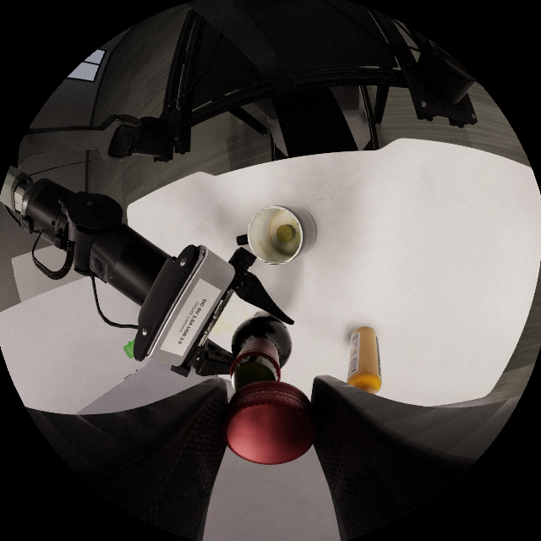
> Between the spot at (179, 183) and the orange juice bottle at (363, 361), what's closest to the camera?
That's the orange juice bottle at (363, 361).
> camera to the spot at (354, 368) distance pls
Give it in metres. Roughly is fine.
0.24 m, roughly.
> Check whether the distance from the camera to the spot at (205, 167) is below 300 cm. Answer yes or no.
yes
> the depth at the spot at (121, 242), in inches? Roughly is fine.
It's about 5 in away.
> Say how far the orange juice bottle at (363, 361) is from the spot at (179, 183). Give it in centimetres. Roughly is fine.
approx 53 cm
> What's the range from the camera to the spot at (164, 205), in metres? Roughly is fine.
Its depth is about 0.45 m.
